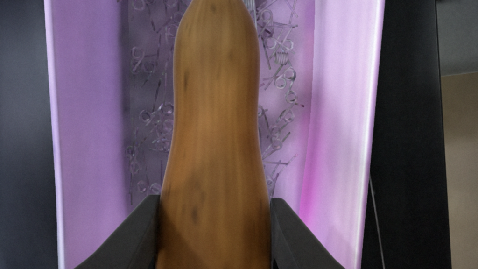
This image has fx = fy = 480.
The horizontal offset in the image from the tool tip to the spring at x=141, y=57 is 2.3 centimeters to the left.
Relative to the gripper, the long grey wire at x=376, y=220 is on the right.
The remaining forward travel before the fingers are even with the spring at x=141, y=57 is 4.6 centimeters.
